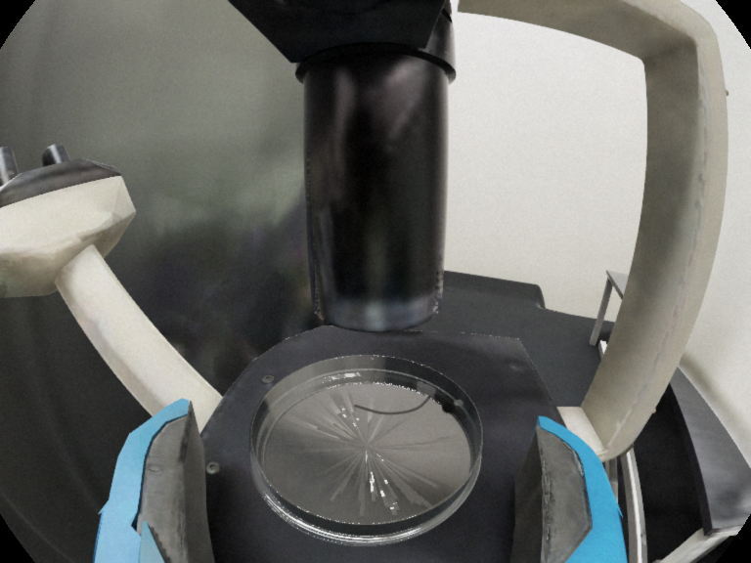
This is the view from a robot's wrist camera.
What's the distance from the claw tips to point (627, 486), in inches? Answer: 10.9 in.
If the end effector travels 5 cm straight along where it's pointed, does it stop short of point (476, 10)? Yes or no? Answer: No.
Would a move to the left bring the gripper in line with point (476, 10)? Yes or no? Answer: No.
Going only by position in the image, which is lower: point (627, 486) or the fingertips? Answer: Point (627, 486).
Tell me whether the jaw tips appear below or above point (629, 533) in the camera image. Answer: Above.
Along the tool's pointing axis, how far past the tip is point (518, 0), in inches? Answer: 0.3 in.
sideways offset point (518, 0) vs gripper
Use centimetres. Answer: Right 5.3 cm.
